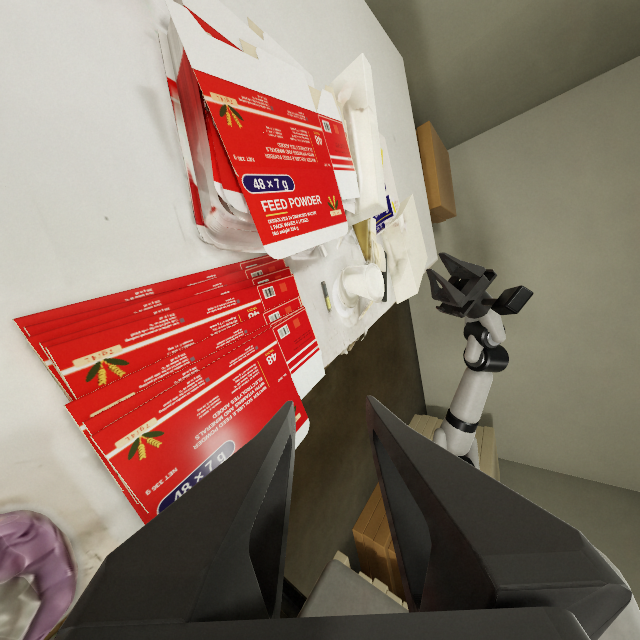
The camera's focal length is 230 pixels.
I want to know how far the white cardboard at (402, 257) is from the camera. 78.4 cm.
Calculate the distance from the red carton at (131, 345) to the white cardboard at (402, 257). 76.1 cm.
Taking depth into account, what's the distance between the point at (216, 447) and the point at (241, 236)? 29.4 cm.
How long would a straight line from the point at (173, 85) to the point at (58, 374) be? 37.4 cm.
Depth reading at the red carton at (131, 345)? 24.4 cm.
Is the point at (165, 314) or is the point at (58, 374) the farther one from the camera? The point at (165, 314).
